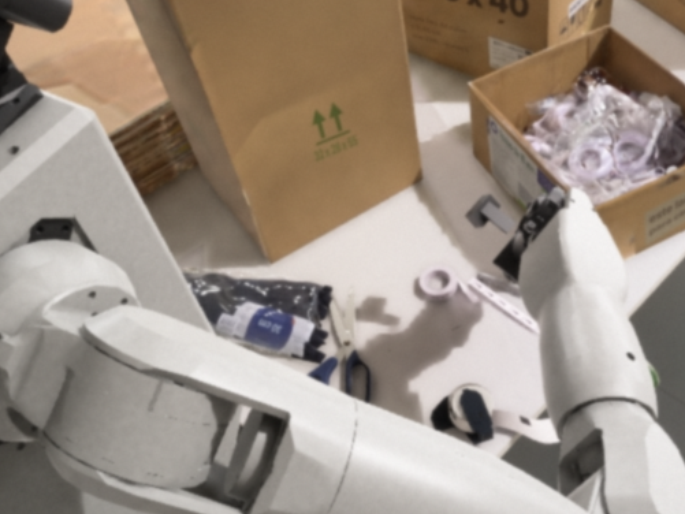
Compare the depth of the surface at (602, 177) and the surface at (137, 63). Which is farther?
surface at (137, 63)
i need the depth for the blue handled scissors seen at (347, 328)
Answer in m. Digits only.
1.28
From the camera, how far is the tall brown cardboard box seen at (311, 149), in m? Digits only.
1.28
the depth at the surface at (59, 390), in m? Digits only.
0.53
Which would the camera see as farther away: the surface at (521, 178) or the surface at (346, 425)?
surface at (521, 178)
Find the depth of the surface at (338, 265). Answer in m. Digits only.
1.38
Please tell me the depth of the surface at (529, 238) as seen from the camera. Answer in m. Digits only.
1.02
